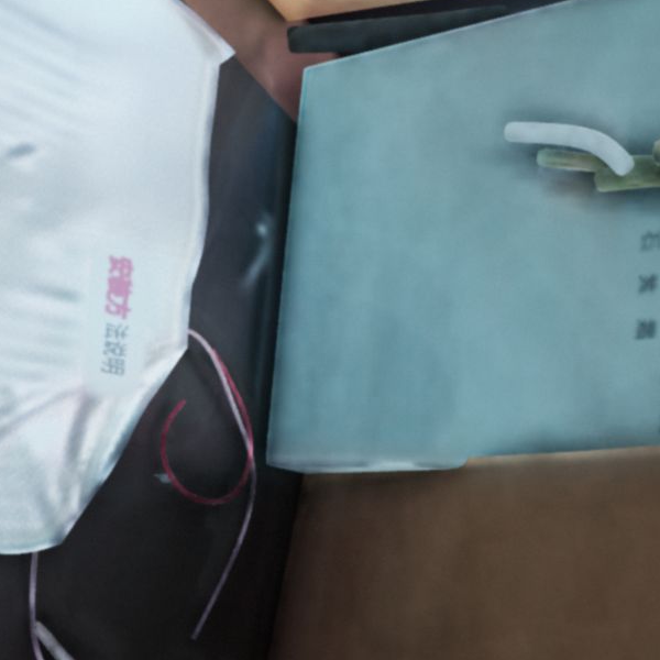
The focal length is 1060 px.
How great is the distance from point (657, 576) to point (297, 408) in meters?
0.146

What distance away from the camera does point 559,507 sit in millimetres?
274

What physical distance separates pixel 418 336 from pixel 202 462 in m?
0.079

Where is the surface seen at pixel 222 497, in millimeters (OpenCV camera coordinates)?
(-35, 55, 342)

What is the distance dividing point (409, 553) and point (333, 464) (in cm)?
4.1

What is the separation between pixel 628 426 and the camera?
0.924 ft

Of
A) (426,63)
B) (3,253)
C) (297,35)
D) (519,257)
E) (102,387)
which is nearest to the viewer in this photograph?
(3,253)

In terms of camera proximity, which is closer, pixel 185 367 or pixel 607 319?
pixel 607 319

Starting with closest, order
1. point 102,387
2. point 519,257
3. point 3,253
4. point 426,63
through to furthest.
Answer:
point 3,253, point 102,387, point 519,257, point 426,63

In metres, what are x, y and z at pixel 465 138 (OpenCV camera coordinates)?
(0.043, -0.060, 0.334)

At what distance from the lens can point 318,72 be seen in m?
0.379

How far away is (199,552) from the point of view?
0.332 m

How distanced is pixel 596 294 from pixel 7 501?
16.7 centimetres

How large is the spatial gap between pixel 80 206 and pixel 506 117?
13.2 centimetres

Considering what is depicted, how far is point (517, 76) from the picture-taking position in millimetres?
328

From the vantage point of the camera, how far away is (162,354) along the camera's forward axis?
30.4 cm

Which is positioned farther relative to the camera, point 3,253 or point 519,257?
point 519,257

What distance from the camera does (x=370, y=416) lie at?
335 millimetres

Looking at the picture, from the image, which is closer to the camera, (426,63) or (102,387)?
(102,387)

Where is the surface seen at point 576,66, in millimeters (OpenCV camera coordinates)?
(73, -78, 316)

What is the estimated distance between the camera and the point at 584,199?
305 mm

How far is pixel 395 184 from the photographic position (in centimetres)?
34.7

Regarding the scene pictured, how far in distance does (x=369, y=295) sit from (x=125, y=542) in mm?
110
